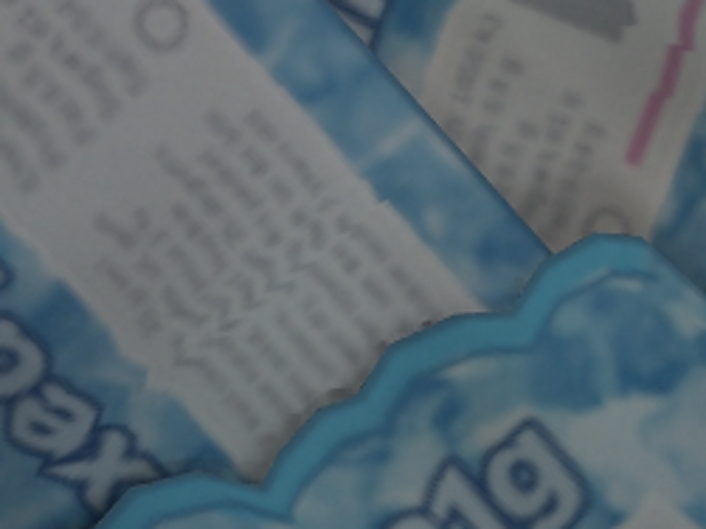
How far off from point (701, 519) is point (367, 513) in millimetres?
36

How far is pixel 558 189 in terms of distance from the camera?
31.2 centimetres

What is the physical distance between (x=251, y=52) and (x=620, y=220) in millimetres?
52

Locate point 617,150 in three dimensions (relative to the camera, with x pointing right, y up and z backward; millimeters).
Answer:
(30, 13, -312)

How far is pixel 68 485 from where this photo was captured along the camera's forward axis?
0.972 feet

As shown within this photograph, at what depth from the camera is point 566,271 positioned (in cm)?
28.9

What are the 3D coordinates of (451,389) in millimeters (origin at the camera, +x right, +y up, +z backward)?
(10, -13, -290)

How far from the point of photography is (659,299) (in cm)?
29.0

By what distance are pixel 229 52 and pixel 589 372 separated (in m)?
0.050

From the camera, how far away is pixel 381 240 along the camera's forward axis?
0.290 m

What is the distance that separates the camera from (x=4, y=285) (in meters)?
0.291

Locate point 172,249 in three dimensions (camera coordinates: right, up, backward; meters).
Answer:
(-0.019, 0.002, -0.290)

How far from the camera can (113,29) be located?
0.930ft

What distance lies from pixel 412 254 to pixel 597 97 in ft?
0.115

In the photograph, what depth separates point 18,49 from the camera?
0.284 meters

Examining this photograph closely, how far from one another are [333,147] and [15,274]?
0.036 metres

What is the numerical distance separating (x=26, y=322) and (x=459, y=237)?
4.6 cm

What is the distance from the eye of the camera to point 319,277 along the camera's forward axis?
11.44 inches
